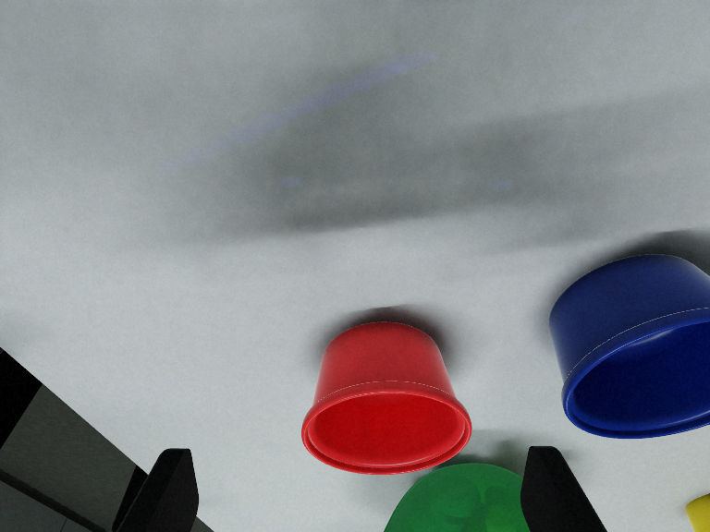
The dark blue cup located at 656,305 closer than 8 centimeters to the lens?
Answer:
No.
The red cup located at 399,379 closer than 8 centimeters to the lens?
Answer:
No.
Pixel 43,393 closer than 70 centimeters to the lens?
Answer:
No.
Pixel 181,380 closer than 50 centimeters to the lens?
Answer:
Yes.
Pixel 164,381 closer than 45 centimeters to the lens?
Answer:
Yes.
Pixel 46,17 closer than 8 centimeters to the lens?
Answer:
No.
